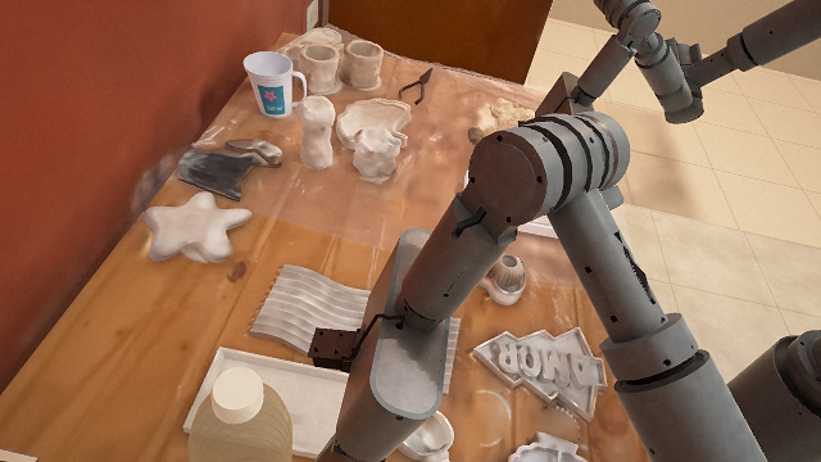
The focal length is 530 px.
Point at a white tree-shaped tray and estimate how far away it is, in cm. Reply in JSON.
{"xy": [549, 392], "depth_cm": 67.1}
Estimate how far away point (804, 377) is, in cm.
75.2
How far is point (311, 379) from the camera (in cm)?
62.7
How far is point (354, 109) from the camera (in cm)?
102.2
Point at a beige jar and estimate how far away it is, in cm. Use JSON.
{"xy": [359, 73], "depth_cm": 108.6}
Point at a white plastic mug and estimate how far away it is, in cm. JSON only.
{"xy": [270, 73], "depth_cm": 99.7}
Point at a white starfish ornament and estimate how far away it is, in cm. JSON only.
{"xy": [180, 222], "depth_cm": 74.6}
